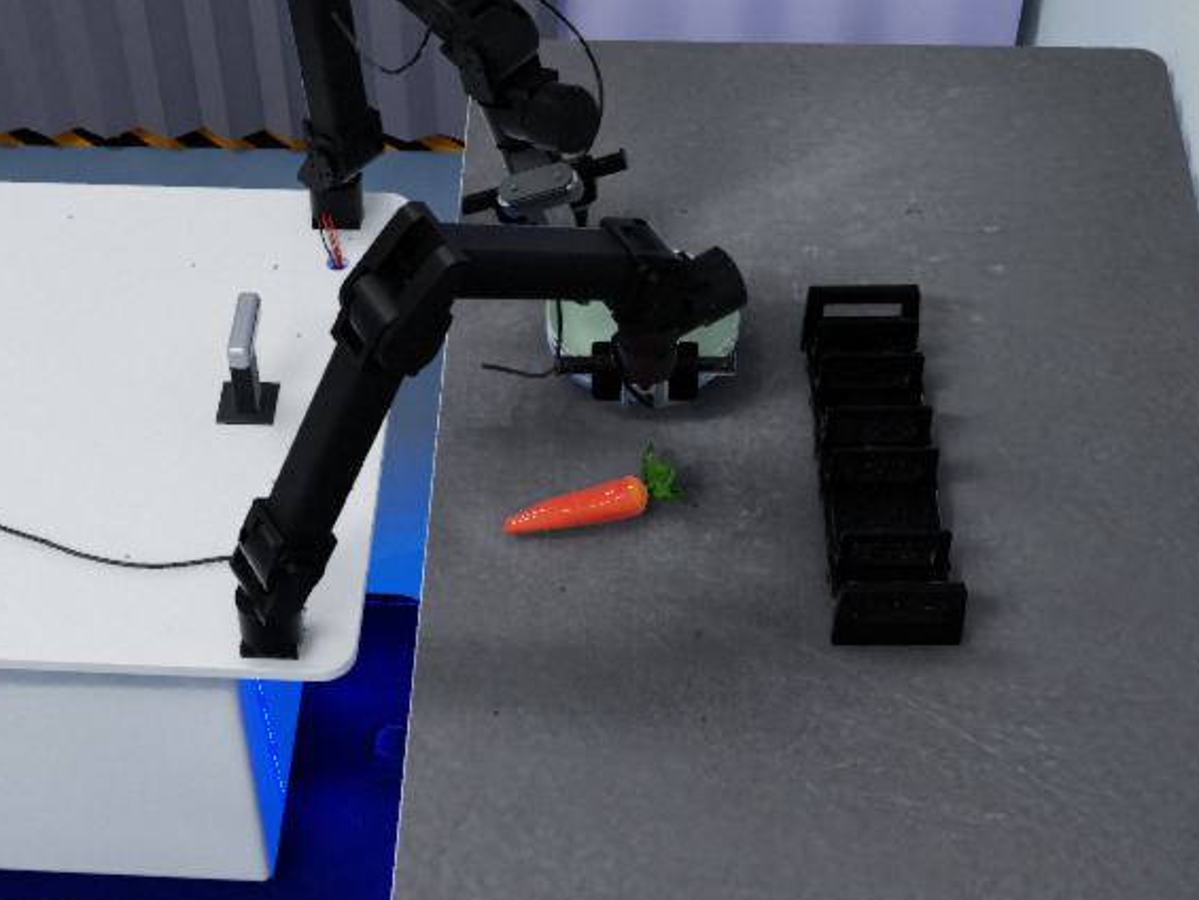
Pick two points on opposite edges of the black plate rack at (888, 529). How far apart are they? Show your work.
True size ≈ 11.9 cm
Opposite edges: (817, 472), (937, 460)
Size in pixels = sqrt((937 - 817)^2 + (472 - 460)^2) = 121 px
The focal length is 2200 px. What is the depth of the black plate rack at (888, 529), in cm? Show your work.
Distance = focal length * true size / size in pixels = 2200 * 11.9 / 121 = 216.4 cm
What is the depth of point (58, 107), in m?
3.702
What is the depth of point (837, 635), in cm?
202.9
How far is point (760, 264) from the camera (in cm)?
238.7
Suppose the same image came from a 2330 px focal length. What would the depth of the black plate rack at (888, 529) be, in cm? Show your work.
Distance = focal length * true size / size in pixels = 2330 * 11.9 / 121 = 229.1 cm
